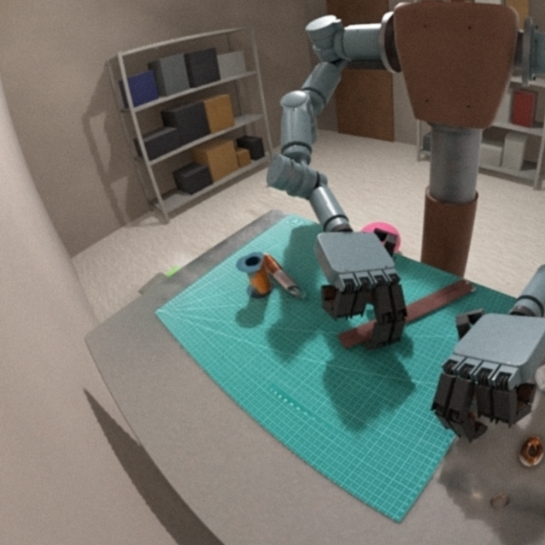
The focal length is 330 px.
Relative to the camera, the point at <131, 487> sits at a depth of 46cm.
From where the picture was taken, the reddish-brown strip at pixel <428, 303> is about 54cm away.
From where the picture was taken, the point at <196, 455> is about 44cm away.
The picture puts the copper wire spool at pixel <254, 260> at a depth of 65cm.
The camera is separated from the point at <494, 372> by 28cm.
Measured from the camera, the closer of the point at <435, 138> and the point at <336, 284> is the point at <336, 284>.
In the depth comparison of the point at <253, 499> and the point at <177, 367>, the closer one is the point at <253, 499>.
